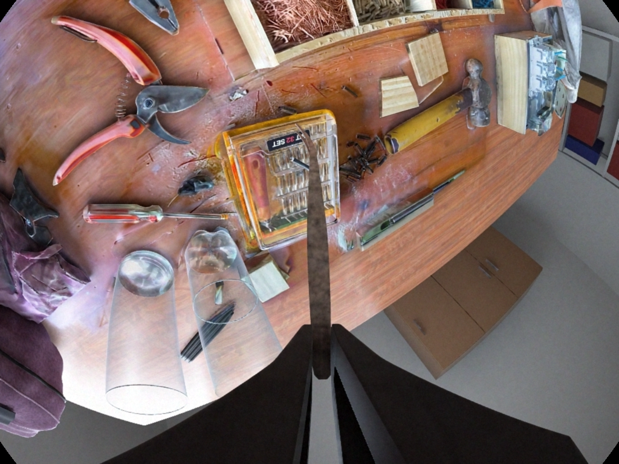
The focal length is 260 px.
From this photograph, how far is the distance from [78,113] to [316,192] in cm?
21.0

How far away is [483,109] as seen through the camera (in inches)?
10.96

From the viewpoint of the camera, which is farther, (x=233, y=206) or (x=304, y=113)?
(x=233, y=206)

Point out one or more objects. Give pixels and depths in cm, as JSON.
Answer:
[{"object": "pruning shears", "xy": [182, 95], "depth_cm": 16.3}, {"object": "ball peen hammer", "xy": [480, 95], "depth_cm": 25.9}, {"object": "long narrow block", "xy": [402, 212], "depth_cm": 34.1}, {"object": "clear plastic bottle", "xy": [239, 341], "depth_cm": 15.1}, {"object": "wooden compartment box", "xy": [241, 20], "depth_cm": 13.5}]

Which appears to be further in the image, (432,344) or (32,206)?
(432,344)

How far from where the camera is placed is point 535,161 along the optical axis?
1.713ft

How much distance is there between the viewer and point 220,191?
0.237m

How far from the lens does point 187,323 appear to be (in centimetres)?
31.7

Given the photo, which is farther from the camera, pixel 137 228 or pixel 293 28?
pixel 137 228

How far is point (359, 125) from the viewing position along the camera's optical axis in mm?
256

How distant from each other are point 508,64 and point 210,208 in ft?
1.537

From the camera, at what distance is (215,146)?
21.0cm

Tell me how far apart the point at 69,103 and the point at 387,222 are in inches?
15.07

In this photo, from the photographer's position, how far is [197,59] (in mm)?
160

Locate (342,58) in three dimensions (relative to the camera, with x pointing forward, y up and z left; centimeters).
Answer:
(20.5, 16.5, -3.1)

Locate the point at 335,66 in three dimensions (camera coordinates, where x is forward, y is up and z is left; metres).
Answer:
(0.208, 0.156, -0.024)

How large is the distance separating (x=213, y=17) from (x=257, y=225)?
0.194 m

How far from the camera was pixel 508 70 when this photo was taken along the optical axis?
10.26 inches
